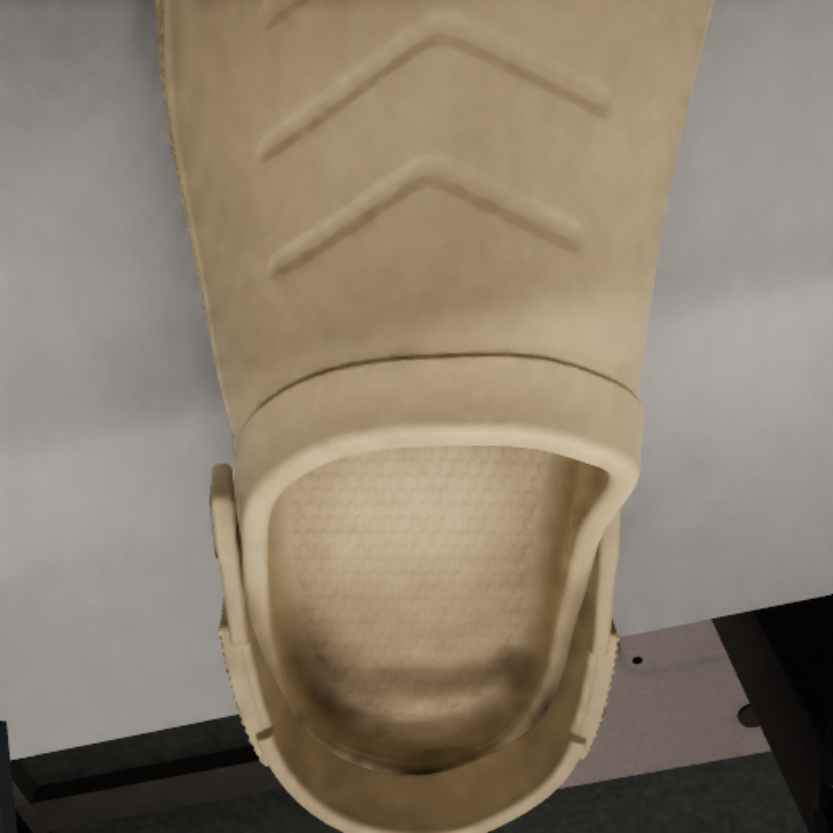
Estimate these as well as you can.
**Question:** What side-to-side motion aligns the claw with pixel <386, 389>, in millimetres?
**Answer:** left 4 mm

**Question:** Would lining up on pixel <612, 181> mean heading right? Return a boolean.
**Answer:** true

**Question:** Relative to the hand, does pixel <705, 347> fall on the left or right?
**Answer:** right

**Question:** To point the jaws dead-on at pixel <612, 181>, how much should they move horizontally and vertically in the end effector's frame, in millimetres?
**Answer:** right 32 mm, up 64 mm

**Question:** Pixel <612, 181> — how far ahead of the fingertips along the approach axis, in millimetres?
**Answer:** 57 mm

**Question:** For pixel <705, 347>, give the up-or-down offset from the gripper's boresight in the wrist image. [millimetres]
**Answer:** up 28 mm

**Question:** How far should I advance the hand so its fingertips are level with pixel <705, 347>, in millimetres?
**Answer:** 144 mm

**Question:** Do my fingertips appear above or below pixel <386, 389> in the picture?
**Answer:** below

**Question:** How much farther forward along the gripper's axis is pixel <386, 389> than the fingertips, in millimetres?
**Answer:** 45 mm

